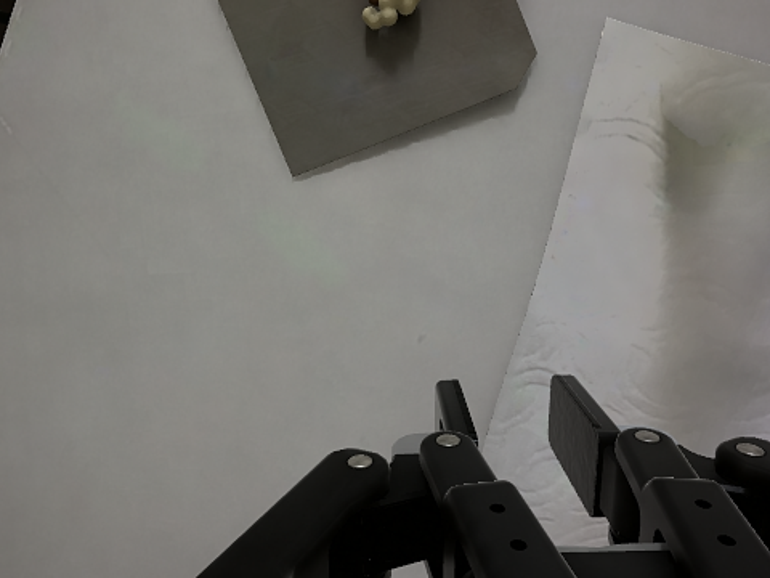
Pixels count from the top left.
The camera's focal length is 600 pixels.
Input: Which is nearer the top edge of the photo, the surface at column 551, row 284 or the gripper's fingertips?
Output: the surface at column 551, row 284
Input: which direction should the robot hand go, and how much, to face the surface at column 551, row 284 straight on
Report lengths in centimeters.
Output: 3.4 centimeters right and 1.8 centimeters up
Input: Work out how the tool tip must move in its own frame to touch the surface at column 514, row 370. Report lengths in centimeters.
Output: 2.1 centimeters right, 1.8 centimeters down and 7.6 centimeters forward
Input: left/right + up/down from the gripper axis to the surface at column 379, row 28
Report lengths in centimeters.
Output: 3.5 centimeters left and 11.5 centimeters up
